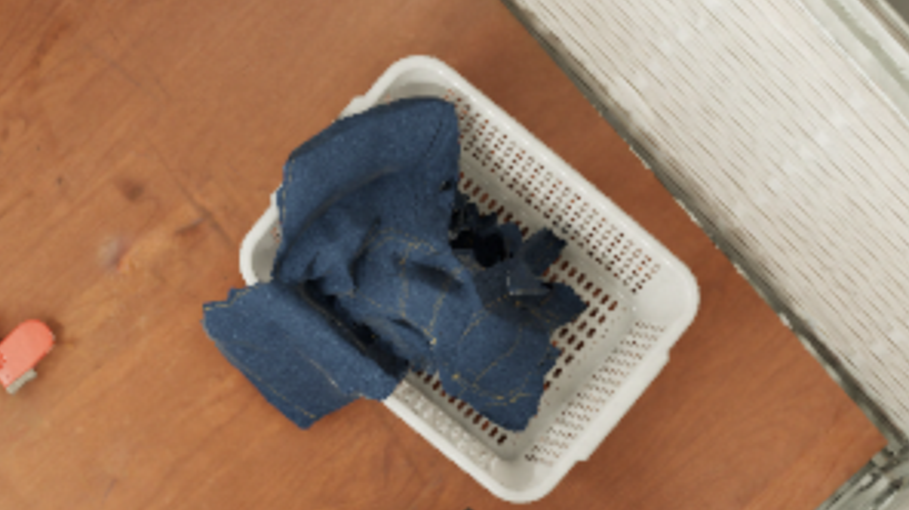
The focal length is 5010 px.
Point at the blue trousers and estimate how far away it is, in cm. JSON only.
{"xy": [351, 250], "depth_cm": 441.3}
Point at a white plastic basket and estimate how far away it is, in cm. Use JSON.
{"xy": [514, 474], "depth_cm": 446.6}
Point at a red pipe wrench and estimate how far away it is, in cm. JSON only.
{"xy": [10, 360], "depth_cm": 446.6}
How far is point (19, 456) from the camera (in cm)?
447.7
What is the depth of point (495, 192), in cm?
454.4
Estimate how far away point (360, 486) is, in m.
4.502
